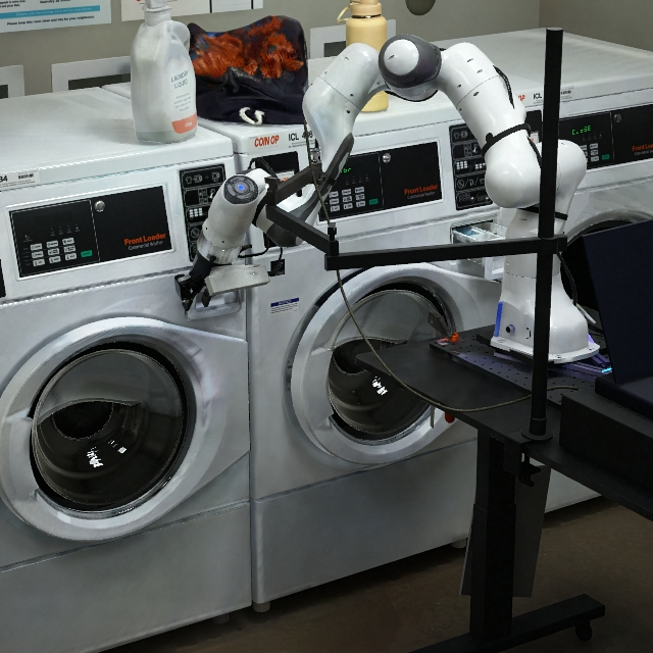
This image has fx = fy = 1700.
What's the z-distance of the laundry detergent bottle near (157, 41) from the camera? Tell me briefly. Close to 3.43 m.
Hey, which is nearer the camera, the spot at (254, 188) or the spot at (470, 24)? Tell me briefly. The nearer one is the spot at (254, 188).
Guess how far the black rectangular box near (611, 430) is from the lens. Tell me briefly. That's 2.84 m.
